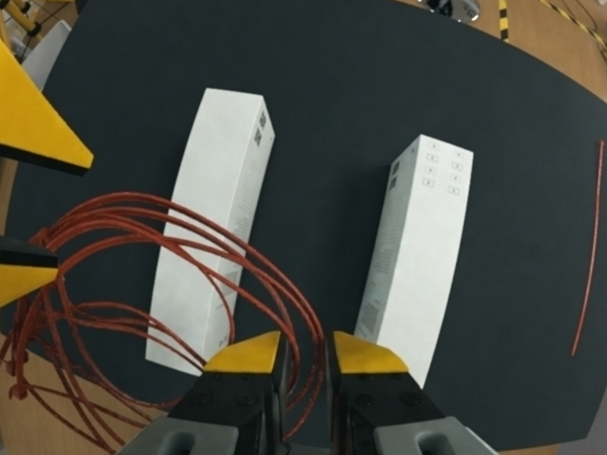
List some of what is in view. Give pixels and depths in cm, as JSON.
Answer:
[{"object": "long white box", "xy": [406, 239], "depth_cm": 28.1}]

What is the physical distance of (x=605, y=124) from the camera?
1.342 ft

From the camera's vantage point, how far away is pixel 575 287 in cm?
38.6

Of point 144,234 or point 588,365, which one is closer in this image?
point 144,234

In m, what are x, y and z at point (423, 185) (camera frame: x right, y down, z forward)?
(0.113, -0.041, 0.285)

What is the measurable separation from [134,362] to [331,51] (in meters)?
0.526

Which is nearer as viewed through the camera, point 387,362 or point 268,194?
point 387,362

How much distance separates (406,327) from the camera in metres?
0.275

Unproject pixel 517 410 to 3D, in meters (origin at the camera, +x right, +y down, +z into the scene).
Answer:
(0.347, 0.294, 0.372)

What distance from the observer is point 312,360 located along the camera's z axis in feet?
1.252

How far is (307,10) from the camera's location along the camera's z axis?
41.9 cm

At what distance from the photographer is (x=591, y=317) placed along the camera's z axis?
38.2 cm

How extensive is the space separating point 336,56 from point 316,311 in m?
0.354

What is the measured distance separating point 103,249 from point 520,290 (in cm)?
61.0

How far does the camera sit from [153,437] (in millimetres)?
51

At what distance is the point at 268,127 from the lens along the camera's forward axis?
1.163ft

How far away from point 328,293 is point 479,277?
0.697ft

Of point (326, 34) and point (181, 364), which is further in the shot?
point (326, 34)
